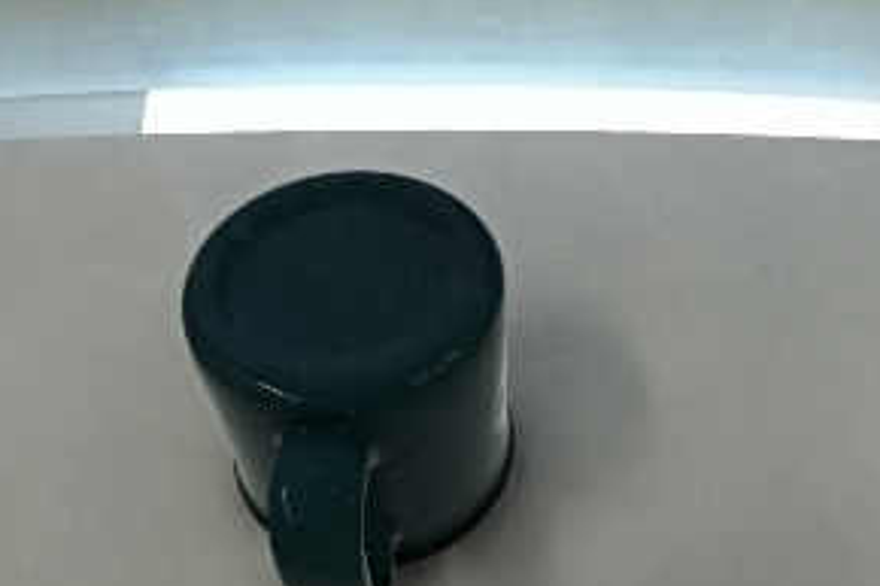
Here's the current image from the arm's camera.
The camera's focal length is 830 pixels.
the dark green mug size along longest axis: 13.0 cm
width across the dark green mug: 8.6 cm
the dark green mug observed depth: 23.2 cm
